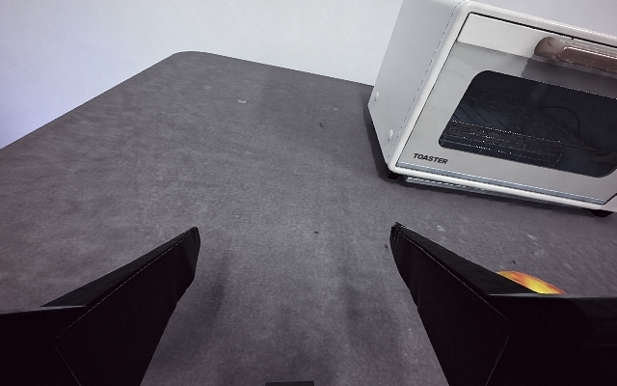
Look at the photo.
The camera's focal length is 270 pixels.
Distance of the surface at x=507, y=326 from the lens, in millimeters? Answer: Maybe 66 millimeters.
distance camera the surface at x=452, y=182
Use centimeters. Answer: 33.8 centimeters.
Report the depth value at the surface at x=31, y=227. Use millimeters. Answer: It's 216 millimeters away.
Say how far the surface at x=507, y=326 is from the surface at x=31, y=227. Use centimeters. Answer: Straight line: 31.2 centimeters.
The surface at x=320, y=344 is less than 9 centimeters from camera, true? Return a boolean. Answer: False
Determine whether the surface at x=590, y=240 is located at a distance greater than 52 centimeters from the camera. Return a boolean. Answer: False
